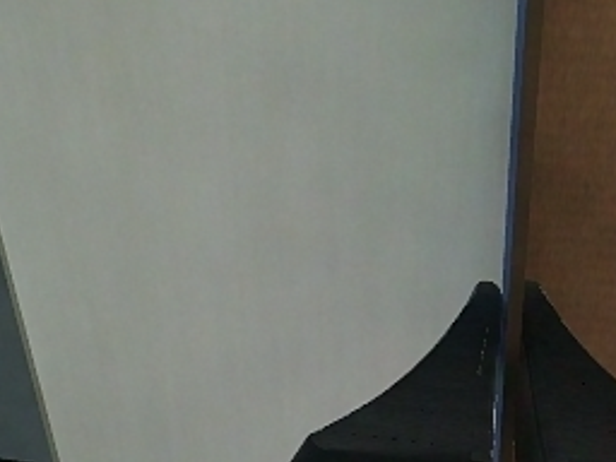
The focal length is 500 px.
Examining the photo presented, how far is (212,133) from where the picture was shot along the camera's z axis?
0.604 feet

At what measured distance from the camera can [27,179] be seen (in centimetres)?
21.8

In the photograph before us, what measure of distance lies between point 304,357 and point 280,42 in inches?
4.63

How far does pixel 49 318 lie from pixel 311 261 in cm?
10.8

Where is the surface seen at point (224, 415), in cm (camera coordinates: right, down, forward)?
(-2.6, 7.2, 23.9)

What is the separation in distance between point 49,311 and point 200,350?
58 millimetres

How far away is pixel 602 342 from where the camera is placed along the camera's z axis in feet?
0.53

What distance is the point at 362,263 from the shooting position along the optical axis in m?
0.19

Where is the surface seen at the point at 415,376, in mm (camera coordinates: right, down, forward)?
(17, 22, 79)

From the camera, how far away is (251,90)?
172 mm

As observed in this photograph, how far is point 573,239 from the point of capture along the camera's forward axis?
0.15 metres

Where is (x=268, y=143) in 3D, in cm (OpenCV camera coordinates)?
(-1.0, -2.9, 17.8)

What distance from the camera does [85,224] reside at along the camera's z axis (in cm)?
21.9

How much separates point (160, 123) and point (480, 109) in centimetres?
10.5

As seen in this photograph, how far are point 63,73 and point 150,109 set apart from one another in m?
0.03

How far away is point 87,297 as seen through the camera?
0.767 ft

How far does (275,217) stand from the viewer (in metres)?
0.19
